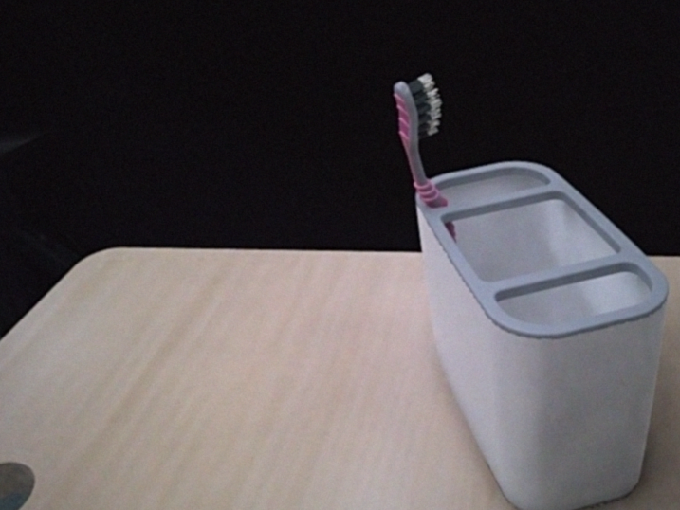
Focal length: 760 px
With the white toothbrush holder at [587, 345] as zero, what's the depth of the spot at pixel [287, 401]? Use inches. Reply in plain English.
The spot at pixel [287, 401] is farther from the camera than the white toothbrush holder at [587, 345] by 6.1 inches.
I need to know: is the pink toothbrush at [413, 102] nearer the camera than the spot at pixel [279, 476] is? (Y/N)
Y
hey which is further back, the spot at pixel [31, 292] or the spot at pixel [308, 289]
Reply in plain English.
Of the spot at pixel [31, 292] and the spot at pixel [308, 289], the more remote from the camera is the spot at pixel [31, 292].
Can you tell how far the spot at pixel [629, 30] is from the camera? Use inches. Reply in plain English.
The picture puts the spot at pixel [629, 30] at a depth of 52.3 inches.
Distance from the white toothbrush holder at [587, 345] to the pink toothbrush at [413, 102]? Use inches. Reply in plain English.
From the pink toothbrush at [413, 102] to the white toothbrush holder at [587, 345] it is 5.3 inches.
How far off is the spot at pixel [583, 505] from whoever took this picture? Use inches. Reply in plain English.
Along the camera's viewing axis, the spot at pixel [583, 505] is 13.6 inches out.
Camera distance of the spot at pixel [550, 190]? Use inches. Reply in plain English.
The spot at pixel [550, 190] appears at a camera distance of 15.1 inches.
